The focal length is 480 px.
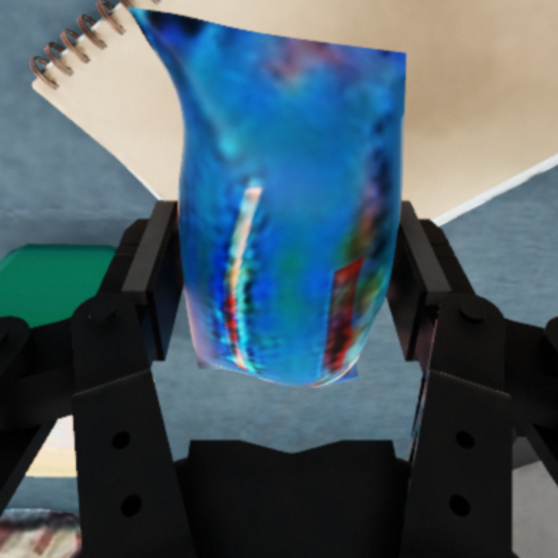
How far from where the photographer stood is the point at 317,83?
0.09 meters

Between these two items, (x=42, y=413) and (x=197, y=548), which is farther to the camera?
(x=42, y=413)

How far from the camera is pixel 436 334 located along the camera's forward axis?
3.67 inches

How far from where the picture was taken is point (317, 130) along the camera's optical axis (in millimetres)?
97

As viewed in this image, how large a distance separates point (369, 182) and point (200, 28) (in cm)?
4.8

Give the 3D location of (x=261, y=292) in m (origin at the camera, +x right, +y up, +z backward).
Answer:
(-0.004, -0.002, -0.120)

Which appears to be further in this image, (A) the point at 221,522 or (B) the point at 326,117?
(B) the point at 326,117

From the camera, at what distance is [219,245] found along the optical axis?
4.44 inches

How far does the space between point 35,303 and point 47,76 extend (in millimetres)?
88

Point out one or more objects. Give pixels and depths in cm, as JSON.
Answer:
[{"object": "blue snack packet", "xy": [324, 193], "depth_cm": 10.3}]

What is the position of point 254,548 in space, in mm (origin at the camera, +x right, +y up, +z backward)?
(-3, -33, -69)

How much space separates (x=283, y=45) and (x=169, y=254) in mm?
55

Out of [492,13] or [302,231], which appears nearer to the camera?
[302,231]

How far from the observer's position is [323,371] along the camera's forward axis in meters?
0.14

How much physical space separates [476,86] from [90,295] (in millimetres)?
172

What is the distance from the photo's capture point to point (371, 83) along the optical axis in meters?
0.10

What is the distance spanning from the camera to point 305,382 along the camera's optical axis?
15.1cm

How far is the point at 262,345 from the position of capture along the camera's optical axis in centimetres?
13.5
